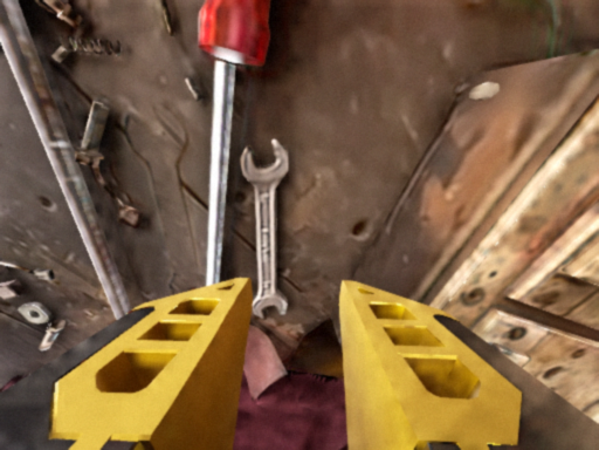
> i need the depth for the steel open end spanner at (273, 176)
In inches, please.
4.3
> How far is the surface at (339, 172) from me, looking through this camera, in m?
0.113
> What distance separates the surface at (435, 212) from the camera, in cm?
9.4
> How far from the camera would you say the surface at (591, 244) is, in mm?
65
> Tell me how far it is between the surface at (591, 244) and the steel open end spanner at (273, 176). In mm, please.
109
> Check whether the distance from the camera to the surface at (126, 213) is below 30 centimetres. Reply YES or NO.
YES
